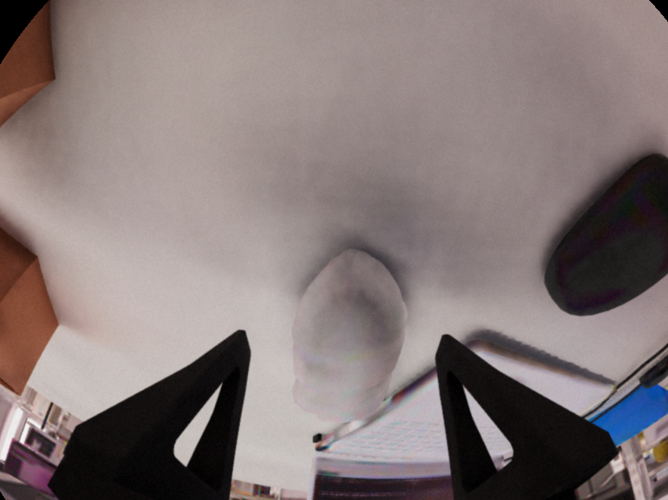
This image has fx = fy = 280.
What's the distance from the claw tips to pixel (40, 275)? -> 22.7 cm
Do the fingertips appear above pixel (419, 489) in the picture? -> yes
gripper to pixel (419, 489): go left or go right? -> right
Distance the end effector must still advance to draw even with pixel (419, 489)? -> 2.1 cm
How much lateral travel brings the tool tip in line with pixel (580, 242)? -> 10.2 cm to the right
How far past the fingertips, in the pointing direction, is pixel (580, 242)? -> 0.6 cm
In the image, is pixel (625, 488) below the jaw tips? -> yes
